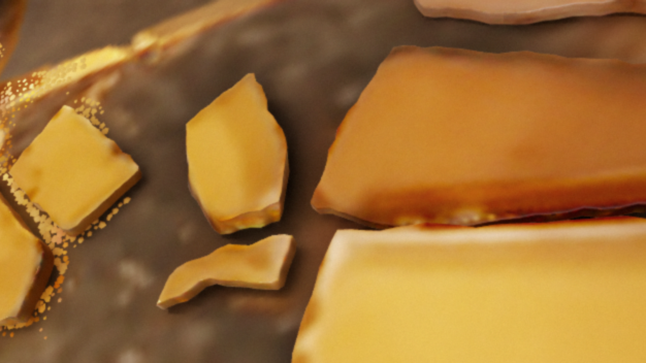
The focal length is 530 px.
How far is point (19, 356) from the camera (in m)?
0.125
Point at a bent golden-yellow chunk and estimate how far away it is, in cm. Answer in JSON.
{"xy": [10, 259], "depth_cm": 13.2}
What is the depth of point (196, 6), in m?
0.156
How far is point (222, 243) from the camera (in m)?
0.117
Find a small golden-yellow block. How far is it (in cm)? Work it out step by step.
Pixel: (49, 173)
Opposite edges: (40, 209), (106, 137)
Apparent size = sqrt((106 - 40)^2 + (209 - 137)^2) = 98 px
Physical size ≈ 2.6 cm
Distance from the camera = focal length * physical size / apparent size = 530 * 2.6 / 98 = 14.1 cm
